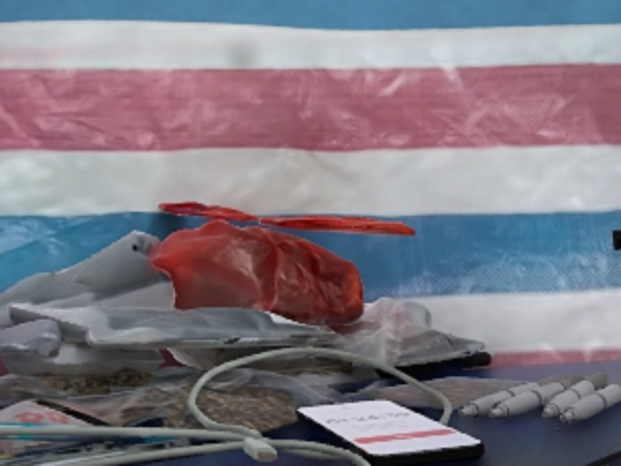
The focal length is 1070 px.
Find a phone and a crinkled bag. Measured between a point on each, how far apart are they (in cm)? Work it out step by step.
Phone: at (363, 430), depth ≈ 62.8 cm
Crinkled bag: at (33, 351), depth ≈ 75.0 cm
Gap across the image ≈ 21.7 cm
Depth gap = 75.0 - 62.8 = 12.2 cm
Straight-line distance = √(gap across the image² + depth gap²) = √(21.7² + 12.2²) = 24.9 cm
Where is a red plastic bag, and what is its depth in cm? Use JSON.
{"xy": [253, 263], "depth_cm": 83.1}
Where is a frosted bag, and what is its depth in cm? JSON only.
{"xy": [180, 322], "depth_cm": 74.6}
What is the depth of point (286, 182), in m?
0.956
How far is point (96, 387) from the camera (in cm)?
74.8
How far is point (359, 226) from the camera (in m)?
0.840
